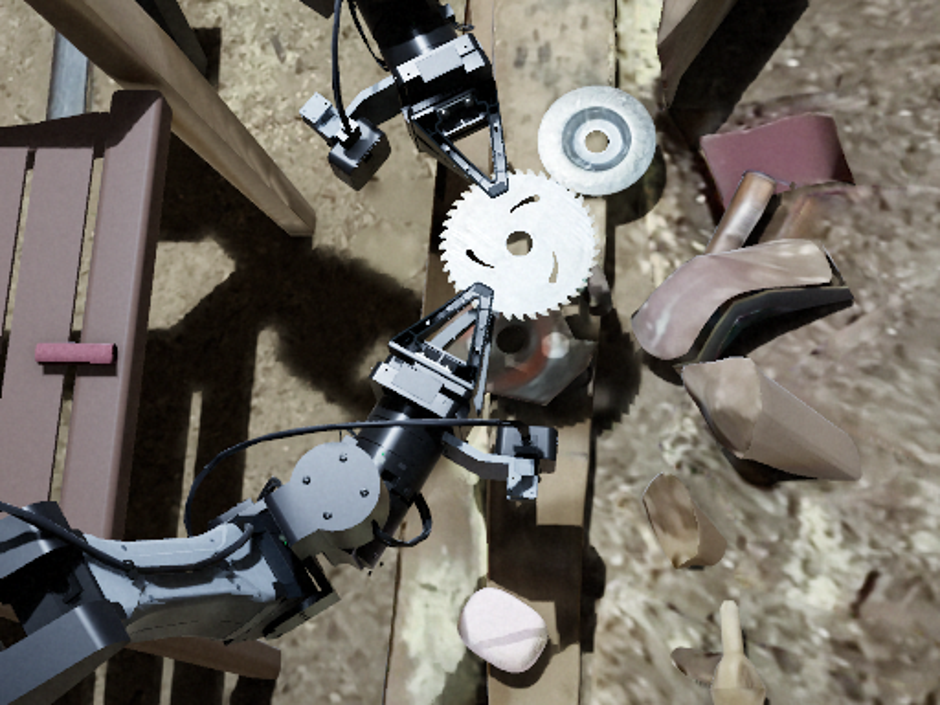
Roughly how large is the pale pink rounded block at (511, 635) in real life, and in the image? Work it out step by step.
Real size ≈ 6.4 cm
Endpoints: (464, 606), (539, 653)
Size in pixels = sqrt((539 - 464)^2 + (653 - 606)^2) = 89 px
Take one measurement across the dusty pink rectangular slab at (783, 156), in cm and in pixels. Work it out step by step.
Real size ≈ 10.7 cm
Endpoints: (712, 171), (840, 145)
Size in pixels = sqrt((840 - 712)^2 + (171 - 145)^2) = 131 px
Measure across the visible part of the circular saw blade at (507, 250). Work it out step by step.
Real size ≈ 10.8 cm
Endpoints: (451, 271), (594, 219)
Size in pixels = sqrt((594 - 451)^2 + (271 - 219)^2) = 152 px
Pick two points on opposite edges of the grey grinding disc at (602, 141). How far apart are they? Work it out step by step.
Real size ≈ 9.3 cm
Endpoints: (538, 141), (655, 141)
Size in pixels = 655 - 538 = 117 px
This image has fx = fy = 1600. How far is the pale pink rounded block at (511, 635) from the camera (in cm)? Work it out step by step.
Depth = focal length * real size / size in pixels = 1600 * 6.4 / 89 = 115.1 cm
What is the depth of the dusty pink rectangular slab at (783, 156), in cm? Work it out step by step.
Depth = focal length * real size / size in pixels = 1600 * 10.7 / 131 = 130.7 cm
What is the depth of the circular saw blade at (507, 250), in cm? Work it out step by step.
Depth = focal length * real size / size in pixels = 1600 * 10.8 / 152 = 113.7 cm
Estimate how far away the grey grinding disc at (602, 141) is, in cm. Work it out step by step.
Depth = focal length * real size / size in pixels = 1600 * 9.3 / 117 = 127.2 cm
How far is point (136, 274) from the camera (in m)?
1.378
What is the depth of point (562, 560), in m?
1.186
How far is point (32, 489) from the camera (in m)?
1.328
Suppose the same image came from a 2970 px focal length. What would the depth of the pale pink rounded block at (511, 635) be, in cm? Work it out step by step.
Depth = focal length * real size / size in pixels = 2970 * 6.4 / 89 = 213.6 cm
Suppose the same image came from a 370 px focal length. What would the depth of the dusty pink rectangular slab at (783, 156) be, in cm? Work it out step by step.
Depth = focal length * real size / size in pixels = 370 * 10.7 / 131 = 30.2 cm
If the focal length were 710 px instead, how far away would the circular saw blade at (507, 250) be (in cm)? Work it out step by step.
Depth = focal length * real size / size in pixels = 710 * 10.8 / 152 = 50.4 cm
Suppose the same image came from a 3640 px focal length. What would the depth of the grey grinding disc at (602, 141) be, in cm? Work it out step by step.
Depth = focal length * real size / size in pixels = 3640 * 9.3 / 117 = 289.3 cm
